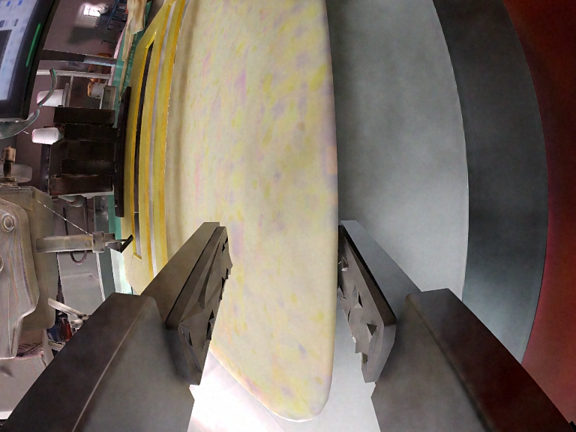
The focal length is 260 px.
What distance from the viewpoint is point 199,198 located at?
0.396ft

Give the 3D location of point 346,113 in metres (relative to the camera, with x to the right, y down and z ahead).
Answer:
(0.020, -0.034, 0.082)

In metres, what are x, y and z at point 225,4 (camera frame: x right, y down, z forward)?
(-0.032, -0.109, 0.101)

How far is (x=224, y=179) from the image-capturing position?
9.8 centimetres

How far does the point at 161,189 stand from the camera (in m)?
0.134

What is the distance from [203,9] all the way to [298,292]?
0.177m

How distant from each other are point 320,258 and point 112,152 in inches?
10.92

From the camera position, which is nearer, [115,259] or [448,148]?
[448,148]

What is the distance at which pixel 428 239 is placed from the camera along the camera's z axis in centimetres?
6.6

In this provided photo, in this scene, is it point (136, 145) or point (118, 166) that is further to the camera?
point (136, 145)

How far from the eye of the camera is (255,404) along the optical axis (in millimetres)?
129

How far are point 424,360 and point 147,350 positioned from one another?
3.3 cm

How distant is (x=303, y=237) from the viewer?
6.4cm

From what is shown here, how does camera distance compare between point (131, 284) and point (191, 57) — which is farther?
point (131, 284)

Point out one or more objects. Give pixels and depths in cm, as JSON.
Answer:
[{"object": "white thread cone", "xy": [44, 133], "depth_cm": 57.1}]

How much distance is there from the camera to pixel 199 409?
0.653 feet

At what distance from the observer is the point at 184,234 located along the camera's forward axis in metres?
0.143

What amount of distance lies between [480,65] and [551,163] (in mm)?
33
